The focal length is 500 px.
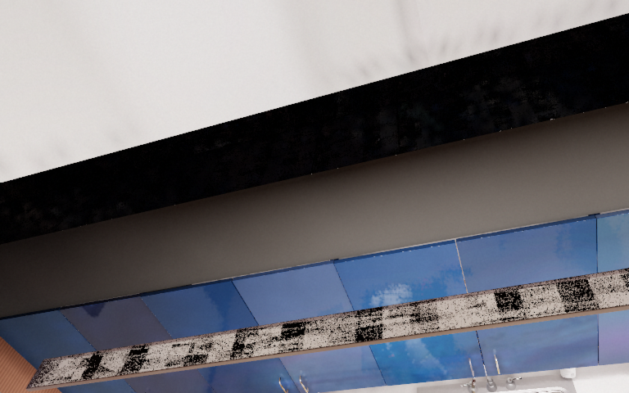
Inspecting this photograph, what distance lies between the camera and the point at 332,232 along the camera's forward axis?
5.969 ft

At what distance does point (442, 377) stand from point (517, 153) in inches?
46.84

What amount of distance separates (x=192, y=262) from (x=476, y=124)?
1235mm

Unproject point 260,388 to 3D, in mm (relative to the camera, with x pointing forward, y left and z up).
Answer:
(2466, 267, -954)

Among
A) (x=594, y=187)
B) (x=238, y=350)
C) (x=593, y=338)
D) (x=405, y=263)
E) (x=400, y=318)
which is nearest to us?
(x=400, y=318)

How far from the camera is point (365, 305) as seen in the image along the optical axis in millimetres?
2008

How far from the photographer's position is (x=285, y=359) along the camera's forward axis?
2289 mm

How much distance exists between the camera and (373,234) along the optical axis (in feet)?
5.920

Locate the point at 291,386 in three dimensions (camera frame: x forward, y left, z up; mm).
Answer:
(2427, 114, -927)

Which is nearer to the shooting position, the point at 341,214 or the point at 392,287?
the point at 341,214

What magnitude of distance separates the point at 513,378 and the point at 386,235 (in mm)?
1475

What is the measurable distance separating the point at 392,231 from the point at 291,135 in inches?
22.33

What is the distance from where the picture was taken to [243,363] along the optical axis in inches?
92.50

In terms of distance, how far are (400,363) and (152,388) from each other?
1.297m

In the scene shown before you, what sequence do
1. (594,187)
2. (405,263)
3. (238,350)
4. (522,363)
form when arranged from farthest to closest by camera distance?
(522,363)
(405,263)
(594,187)
(238,350)

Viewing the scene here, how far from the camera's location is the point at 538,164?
155.9cm

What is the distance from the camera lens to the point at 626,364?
8.591 feet

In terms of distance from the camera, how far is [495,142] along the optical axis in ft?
5.011

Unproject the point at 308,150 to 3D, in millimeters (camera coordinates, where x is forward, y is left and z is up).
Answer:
(2034, 25, 190)

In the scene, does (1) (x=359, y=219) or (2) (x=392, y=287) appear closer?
(1) (x=359, y=219)

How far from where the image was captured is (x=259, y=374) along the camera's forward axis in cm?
239.2

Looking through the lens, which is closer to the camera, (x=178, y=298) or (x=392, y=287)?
(x=392, y=287)

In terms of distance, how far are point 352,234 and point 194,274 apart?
691 millimetres
